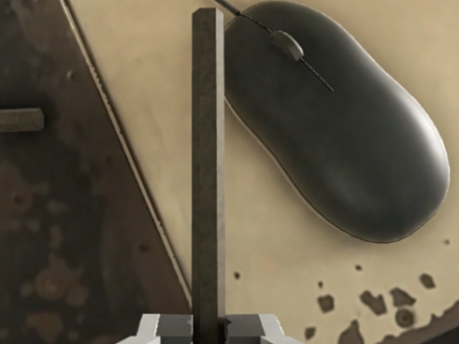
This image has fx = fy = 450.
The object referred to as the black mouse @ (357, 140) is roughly 11.8 cm long.
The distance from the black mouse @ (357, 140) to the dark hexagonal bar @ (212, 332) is 9.3 cm.
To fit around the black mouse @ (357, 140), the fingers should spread 5.9 cm.
